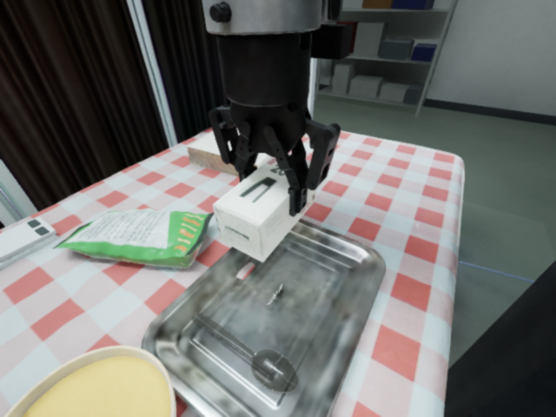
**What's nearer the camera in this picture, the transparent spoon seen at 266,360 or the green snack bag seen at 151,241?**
The transparent spoon.

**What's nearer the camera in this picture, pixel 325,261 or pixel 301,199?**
Pixel 301,199.

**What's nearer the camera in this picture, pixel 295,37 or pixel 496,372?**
Pixel 295,37.

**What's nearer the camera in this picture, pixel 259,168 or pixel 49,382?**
Pixel 49,382.

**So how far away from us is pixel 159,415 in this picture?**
7.2 inches.

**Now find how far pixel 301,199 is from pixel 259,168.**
2.7 inches.

